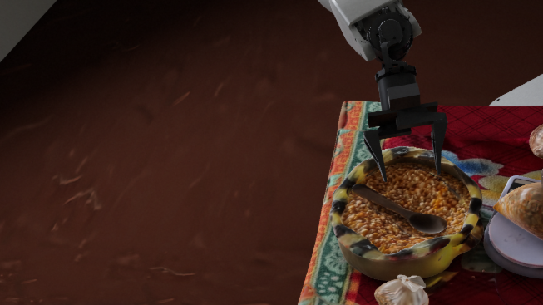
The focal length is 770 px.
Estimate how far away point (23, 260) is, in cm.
263.3
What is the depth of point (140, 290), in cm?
239.3
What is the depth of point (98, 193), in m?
2.833
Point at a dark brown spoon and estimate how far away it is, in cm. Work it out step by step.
Position in the image: (427, 223)
Endpoints: (351, 190), (444, 230)
Span in pixels = √((444 − 351)² + (230 − 190)²) = 101 px
Actual span ≈ 17.6 cm
Depth = focal length × actual span ÷ span in pixels = 770 × 17.6 ÷ 101 = 134.2 cm
